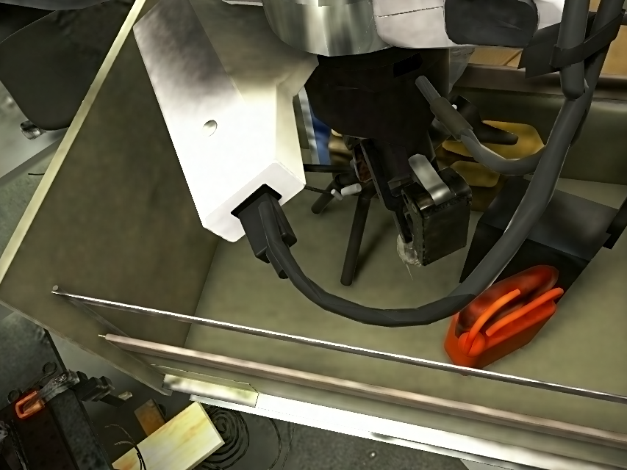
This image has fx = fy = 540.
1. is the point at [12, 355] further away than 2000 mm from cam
nope
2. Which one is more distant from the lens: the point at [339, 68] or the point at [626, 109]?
the point at [626, 109]
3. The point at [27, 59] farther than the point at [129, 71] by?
1274 mm
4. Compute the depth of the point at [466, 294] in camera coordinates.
123 mm
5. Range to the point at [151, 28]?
252 mm
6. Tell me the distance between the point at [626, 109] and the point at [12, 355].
943 mm
